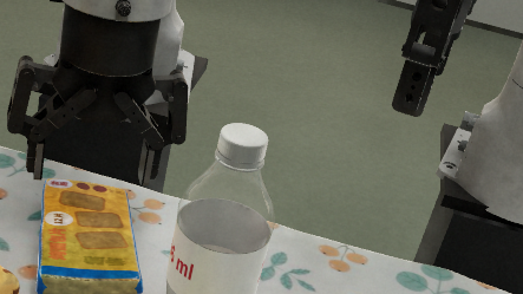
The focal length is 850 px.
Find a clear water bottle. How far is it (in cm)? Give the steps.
Location: (210, 226)
Opposite edges: (168, 257), (258, 281)
Span in the image = √((258 − 168)² + (281 − 257)²) = 93 px
Real span ≈ 6.3 cm
Depth = focal length × real span / span in the image = 850 × 6.3 / 93 = 57.6 cm
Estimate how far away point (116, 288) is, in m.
0.705
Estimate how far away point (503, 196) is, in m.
0.955
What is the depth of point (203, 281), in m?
0.565
